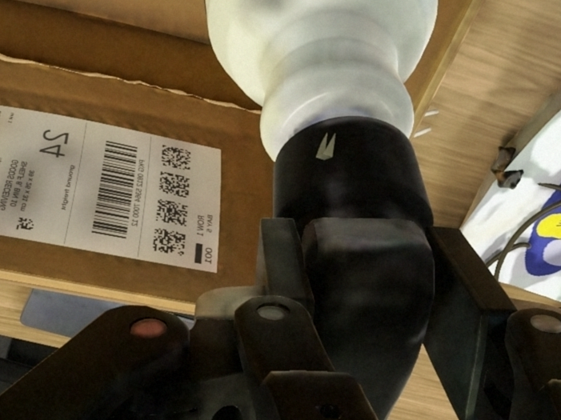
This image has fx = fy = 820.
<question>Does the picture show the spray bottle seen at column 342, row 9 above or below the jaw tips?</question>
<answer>Above</answer>
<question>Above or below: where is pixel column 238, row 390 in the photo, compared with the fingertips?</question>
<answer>Below</answer>
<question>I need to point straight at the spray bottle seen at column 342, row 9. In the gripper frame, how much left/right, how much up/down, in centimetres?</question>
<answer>right by 0.3, then up by 4.6</answer>
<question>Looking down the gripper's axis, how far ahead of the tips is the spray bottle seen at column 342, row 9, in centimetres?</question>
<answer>5.2</answer>
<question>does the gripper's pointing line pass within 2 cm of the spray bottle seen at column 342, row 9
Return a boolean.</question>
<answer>False</answer>
